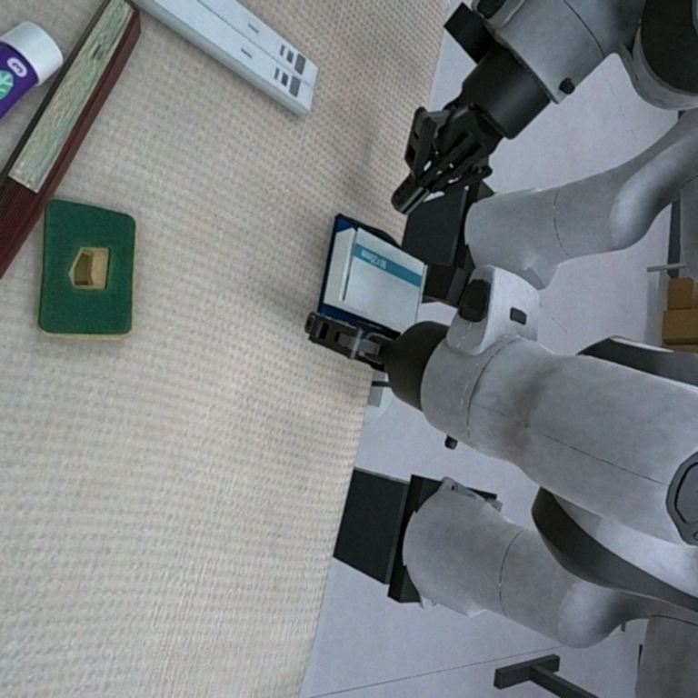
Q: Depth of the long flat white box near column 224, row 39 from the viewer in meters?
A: About 0.463m.
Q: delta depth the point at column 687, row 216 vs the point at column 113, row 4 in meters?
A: About 0.141m.
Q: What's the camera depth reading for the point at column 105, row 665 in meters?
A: About 0.402m.
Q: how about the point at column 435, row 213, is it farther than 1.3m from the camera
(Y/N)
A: N.
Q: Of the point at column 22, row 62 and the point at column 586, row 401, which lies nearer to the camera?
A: The point at column 586, row 401.
